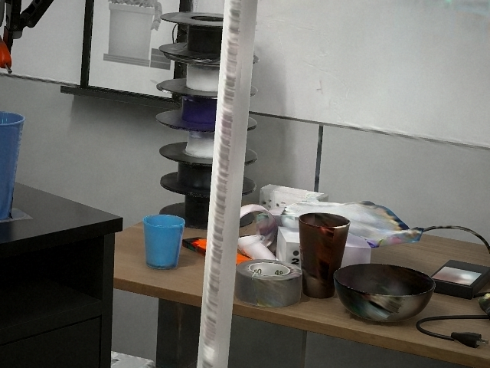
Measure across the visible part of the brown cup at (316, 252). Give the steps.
Actual size ≈ 15.1 cm
Opposite edges: (307, 296), (325, 213)
Size in pixels = sqrt((325 - 307)^2 + (296 - 213)^2) = 85 px
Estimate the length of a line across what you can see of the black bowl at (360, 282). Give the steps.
Actual size ≈ 15.8 cm
Opposite edges: (336, 292), (433, 292)
Size in pixels = 433 - 336 = 97 px
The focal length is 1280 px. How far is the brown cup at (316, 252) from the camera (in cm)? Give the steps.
Depth = focal length * actual size / size in pixels = 1280 * 15.1 / 85 = 227.4 cm
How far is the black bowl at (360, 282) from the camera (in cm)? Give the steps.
Depth = focal length * actual size / size in pixels = 1280 * 15.8 / 97 = 208.5 cm
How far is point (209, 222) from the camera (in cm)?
134.3
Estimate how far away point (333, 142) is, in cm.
274.0
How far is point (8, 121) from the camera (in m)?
1.72
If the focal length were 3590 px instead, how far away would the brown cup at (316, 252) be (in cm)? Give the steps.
Depth = focal length * actual size / size in pixels = 3590 * 15.1 / 85 = 637.8 cm
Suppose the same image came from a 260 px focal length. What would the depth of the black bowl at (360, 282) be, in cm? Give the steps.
Depth = focal length * actual size / size in pixels = 260 * 15.8 / 97 = 42.4 cm
